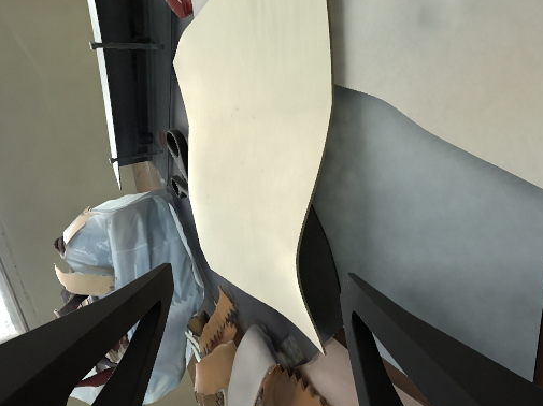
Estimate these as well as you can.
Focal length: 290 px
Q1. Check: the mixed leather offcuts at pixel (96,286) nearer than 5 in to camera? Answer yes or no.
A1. no

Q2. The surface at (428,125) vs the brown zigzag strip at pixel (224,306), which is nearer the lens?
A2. the surface at (428,125)

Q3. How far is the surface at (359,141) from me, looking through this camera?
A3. 11.7 cm

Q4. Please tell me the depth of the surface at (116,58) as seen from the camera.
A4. 32.4 cm

